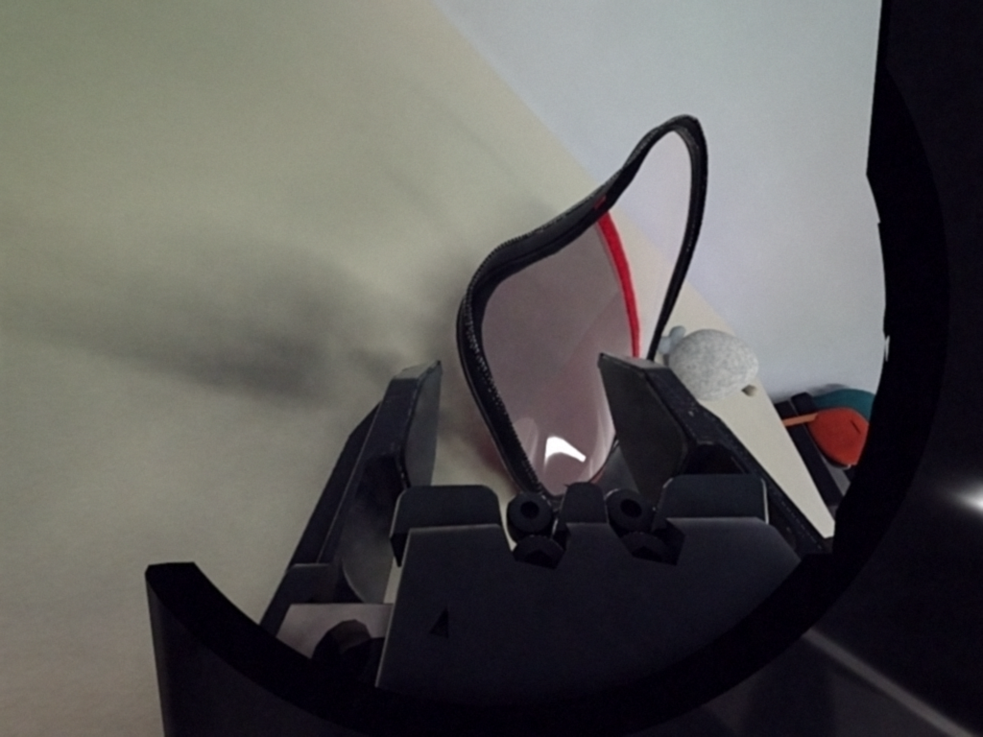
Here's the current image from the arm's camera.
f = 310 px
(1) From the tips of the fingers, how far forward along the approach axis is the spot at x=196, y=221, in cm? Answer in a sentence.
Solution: The approach depth from the fingertips to the spot at x=196, y=221 is about 3.1cm.
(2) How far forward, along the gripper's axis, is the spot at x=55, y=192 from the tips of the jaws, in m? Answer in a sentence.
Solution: Along the gripper's pointing direction, the spot at x=55, y=192 lies ahead of the fingertips by 0.012m.
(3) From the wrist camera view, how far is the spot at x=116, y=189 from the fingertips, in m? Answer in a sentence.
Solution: From the fingertips, the distance to the spot at x=116, y=189 comes to 0.142m.
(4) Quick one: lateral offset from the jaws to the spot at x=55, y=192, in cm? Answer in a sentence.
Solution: The left/right displacement of the spot at x=55, y=192 relative to the tool tip is 13.6cm to the left.
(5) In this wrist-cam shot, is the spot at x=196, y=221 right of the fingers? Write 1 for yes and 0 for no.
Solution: 0
